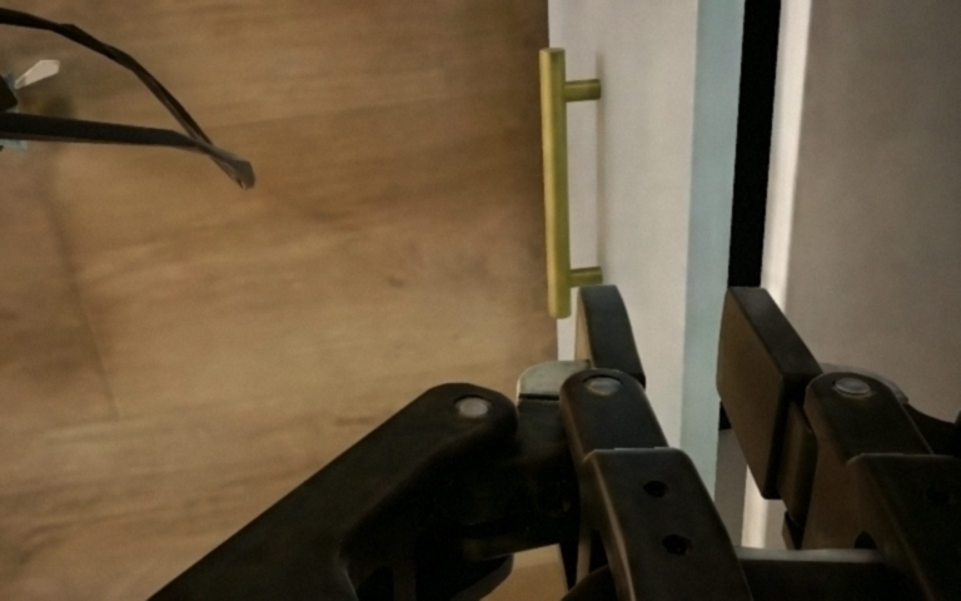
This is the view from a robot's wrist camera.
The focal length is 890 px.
EE-frame delta to the spot at pixel <876, 61> = Right 8.1 cm, up 3.0 cm, forward 12.8 cm.
the spot at pixel <934, 308> sideways correction = Right 11.9 cm.
TCP advance needed to reach the spot at pixel <934, 308> = 13.4 cm.
forward reach from the jaw tips to the spot at pixel <787, 251> = 12.6 cm.
